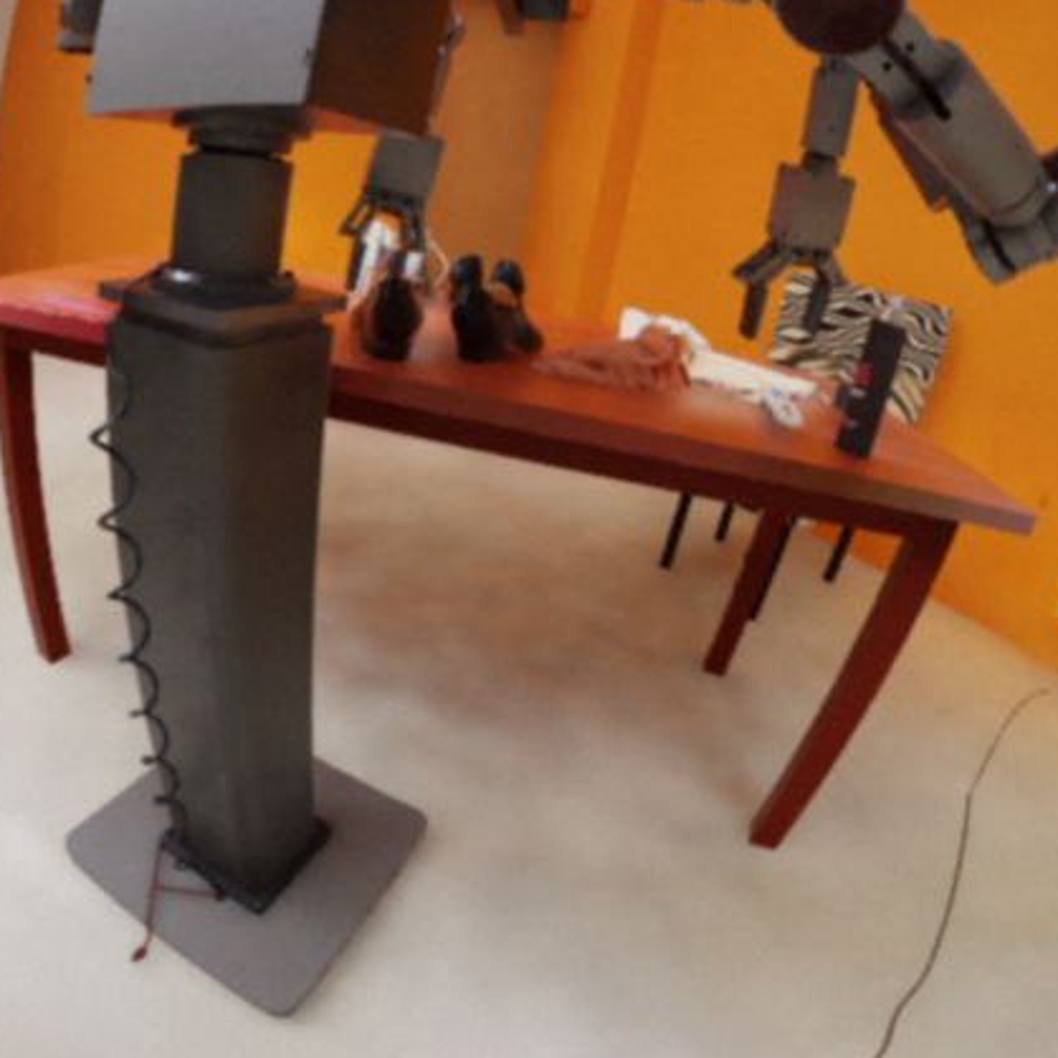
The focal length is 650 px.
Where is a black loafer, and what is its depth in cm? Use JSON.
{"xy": [398, 320], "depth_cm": 70.6}
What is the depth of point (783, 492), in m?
0.741
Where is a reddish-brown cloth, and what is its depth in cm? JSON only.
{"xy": [651, 353], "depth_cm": 85.4}
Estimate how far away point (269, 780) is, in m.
0.651
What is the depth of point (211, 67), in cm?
37.6
